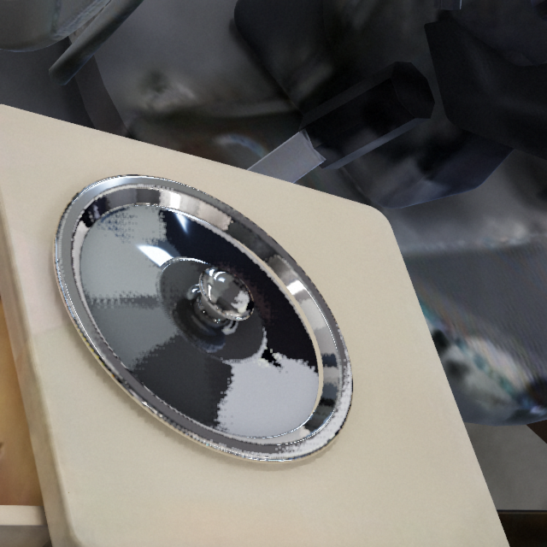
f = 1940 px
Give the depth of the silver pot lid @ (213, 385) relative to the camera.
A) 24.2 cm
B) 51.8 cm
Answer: B) 51.8 cm
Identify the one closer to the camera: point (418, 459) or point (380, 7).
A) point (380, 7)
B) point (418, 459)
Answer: B) point (418, 459)
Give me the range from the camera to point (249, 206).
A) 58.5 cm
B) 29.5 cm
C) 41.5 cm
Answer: A) 58.5 cm
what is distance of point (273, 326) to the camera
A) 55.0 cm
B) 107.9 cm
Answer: A) 55.0 cm
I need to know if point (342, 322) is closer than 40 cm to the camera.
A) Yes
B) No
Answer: B) No
